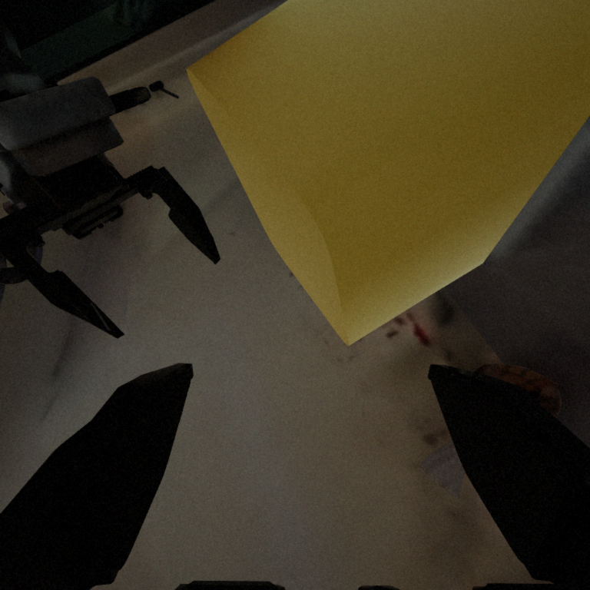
- Please report the distance between the lens and the surface at x=364, y=95. Roughly is fine.
- roughly 12 cm
- For the surface at x=235, y=87 and the surface at x=372, y=219, whose distance to the camera is larger?
- the surface at x=235, y=87
- How far back from the lens is the surface at x=330, y=223? Roughly is fine.
- roughly 11 cm
